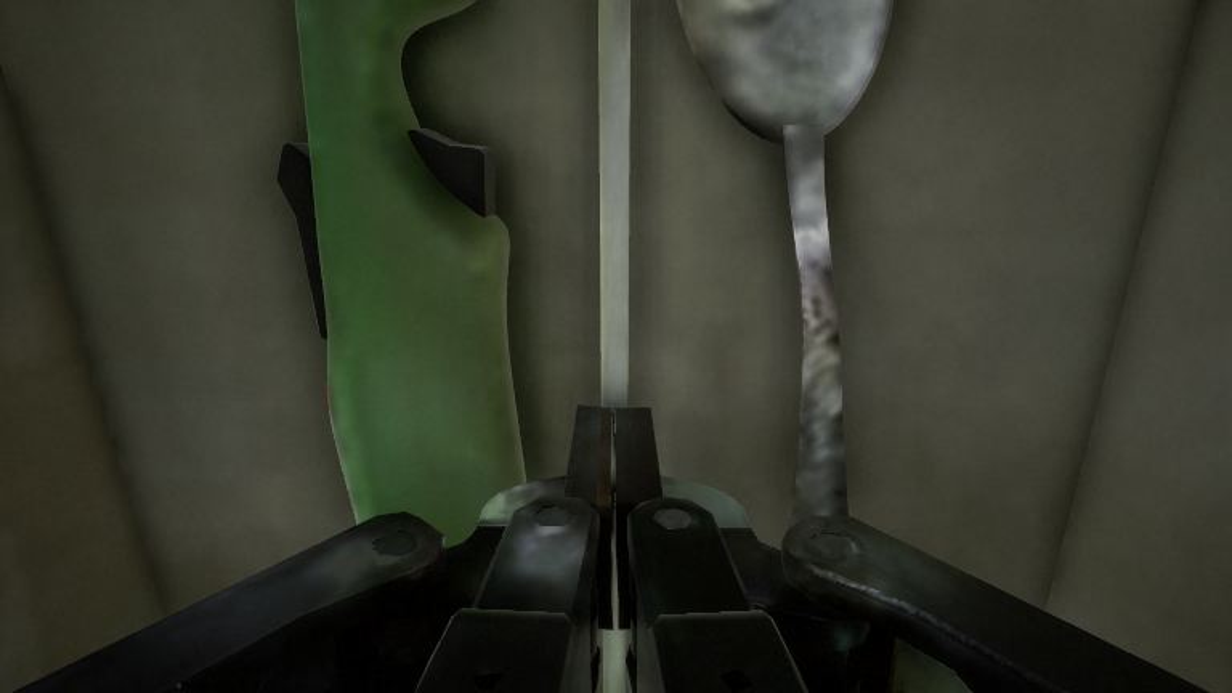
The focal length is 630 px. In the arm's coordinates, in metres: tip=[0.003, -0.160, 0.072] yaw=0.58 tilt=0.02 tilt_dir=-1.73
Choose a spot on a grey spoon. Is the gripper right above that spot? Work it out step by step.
Grey spoon: pixel (785, 61)
Going straight down, the gripper lands at: (616, 406)
Error right in the image ≈ 0.034 m
Error up in the image ≈ 0.075 m
Image right, in the arm's axes = (cos(yaw), sin(yaw)) = (cos(0.58), sin(0.58)) = (0.836, 0.548)
Image up, in the arm's axes = (-sin(yaw), cos(yaw)) = (-0.548, 0.836)
Move = error right × image right + error up × image up = 0.034 × (0.836, 0.548) + 0.075 × (-0.548, 0.836) = (-0.013, 0.081) m
Goal = tip + move = (0.003, -0.160) + (-0.013, 0.081) = (-0.010, -0.079) m
Length of the move = √((-0.013)² + 0.081²) = 0.082 m
Lined up (within 0.02 m)? 0.082 ≥ 0.02, so no
